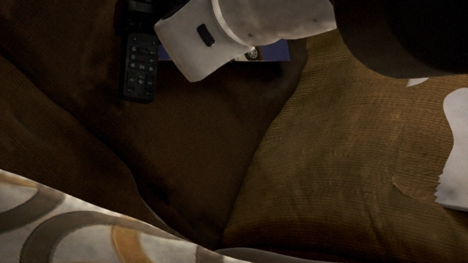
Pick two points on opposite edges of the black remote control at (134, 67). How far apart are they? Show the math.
Physical span ≈ 4.5 cm
Edge pixels: (119, 67), (157, 69)
Apparent span = √((157 − 119)² + (69 − 67)²) = 38 px
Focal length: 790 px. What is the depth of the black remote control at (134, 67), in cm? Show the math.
Distance from the camera = focal length × physical span / apparent span = 790 × 4.5 / 38 = 93.6 cm
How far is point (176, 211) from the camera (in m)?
1.008
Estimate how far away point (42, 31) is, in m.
0.896
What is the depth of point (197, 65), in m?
0.710
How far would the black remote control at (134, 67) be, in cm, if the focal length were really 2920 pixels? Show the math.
Distance from the camera = focal length × physical span / apparent span = 2920 × 4.5 / 38 = 345.8 cm
